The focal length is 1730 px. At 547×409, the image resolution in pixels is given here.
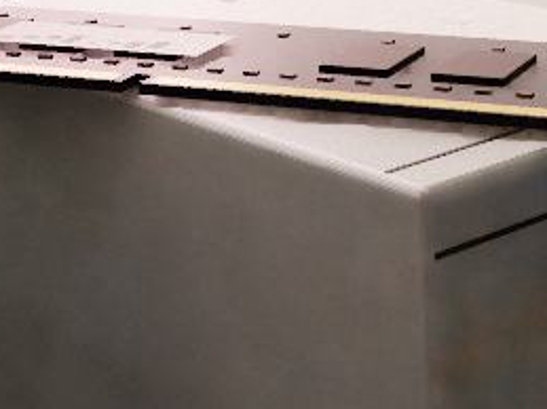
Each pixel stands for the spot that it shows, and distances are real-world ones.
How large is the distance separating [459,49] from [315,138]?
0.101ft

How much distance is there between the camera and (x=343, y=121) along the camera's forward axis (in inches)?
7.53

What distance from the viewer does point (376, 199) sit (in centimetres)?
17.4

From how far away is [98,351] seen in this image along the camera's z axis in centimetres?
22.9

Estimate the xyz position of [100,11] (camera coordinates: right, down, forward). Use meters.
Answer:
(-0.025, -0.028, 0.249)

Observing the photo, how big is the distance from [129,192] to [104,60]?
0.054 feet

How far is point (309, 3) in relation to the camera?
24.6 cm

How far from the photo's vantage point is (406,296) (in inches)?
6.85

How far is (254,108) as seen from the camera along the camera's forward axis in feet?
0.65

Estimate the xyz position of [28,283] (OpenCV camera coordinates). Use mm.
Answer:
(-34, 11, 240)

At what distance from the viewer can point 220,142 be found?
0.19 metres

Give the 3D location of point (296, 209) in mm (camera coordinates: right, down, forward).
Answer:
(2, 1, 185)

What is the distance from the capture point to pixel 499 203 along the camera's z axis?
174 millimetres

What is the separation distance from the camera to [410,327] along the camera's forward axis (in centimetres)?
17.5
